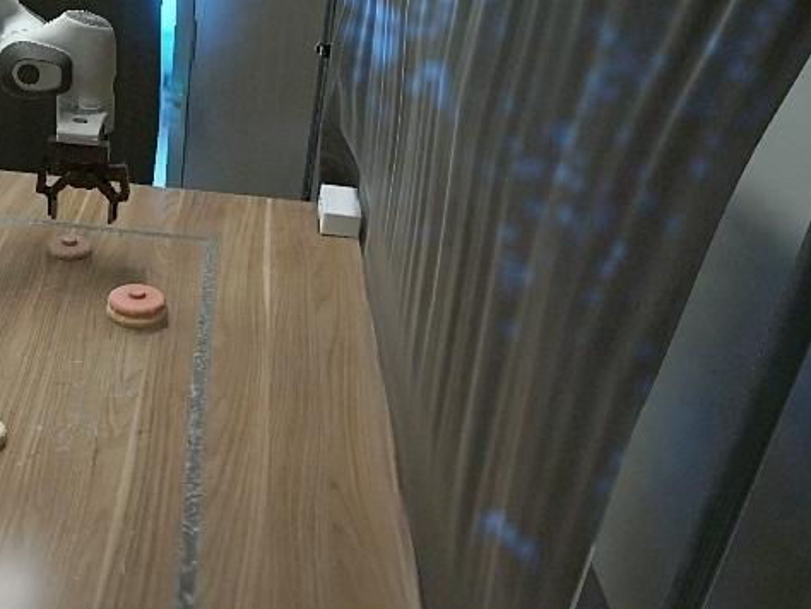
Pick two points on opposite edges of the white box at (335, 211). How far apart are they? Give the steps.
Real span ~ 7.8 cm
Edges: (318, 211), (360, 211)
Span in pixels = 360 - 318 = 42 px
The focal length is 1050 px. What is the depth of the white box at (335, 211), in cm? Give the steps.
Depth = focal length * real span / span in pixels = 1050 * 7.8 / 42 = 195.0 cm
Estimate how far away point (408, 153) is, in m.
1.416
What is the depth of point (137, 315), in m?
1.561
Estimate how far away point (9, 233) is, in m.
1.808
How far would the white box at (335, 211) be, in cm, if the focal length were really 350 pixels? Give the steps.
Depth = focal length * real span / span in pixels = 350 * 7.8 / 42 = 65.0 cm
